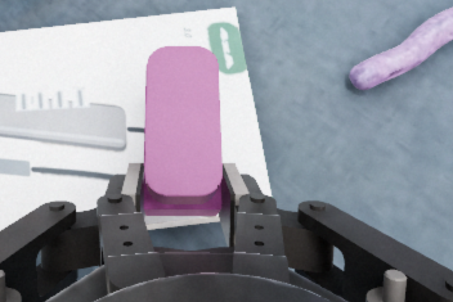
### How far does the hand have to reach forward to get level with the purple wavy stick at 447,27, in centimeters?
8.2

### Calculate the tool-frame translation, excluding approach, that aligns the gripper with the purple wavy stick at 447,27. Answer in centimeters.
right: 15.0 / up: 6.2

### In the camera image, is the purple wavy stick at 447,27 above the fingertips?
yes

